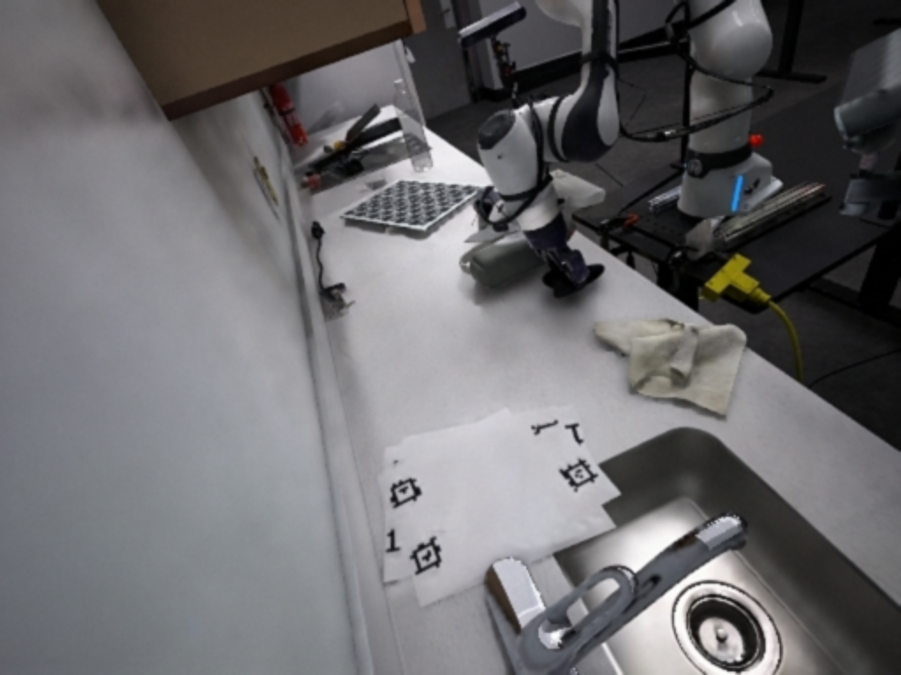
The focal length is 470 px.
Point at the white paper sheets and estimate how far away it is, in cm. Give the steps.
Pixel: (447, 528)
Edges: (385, 532), (585, 451)
Size in pixels = √((585 − 385)² + (532 − 451)²) = 216 px
Real size ≈ 29.6 cm
Distance from the camera = focal length × real size ÷ size in pixels = 470 × 29.6 ÷ 216 = 64.4 cm
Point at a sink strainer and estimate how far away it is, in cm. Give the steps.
Pixel: (725, 635)
Edges: (702, 655), (745, 611)
Size in pixels = √((745 − 702)² + (655 − 611)²) = 62 px
Real size ≈ 7.8 cm
Distance from the camera = focal length × real size ÷ size in pixels = 470 × 7.8 ÷ 62 = 59.1 cm
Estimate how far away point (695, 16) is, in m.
0.828
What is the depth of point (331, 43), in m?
0.590
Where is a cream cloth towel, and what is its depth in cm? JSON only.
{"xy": [681, 347], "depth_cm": 70.0}
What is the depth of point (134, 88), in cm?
50.6
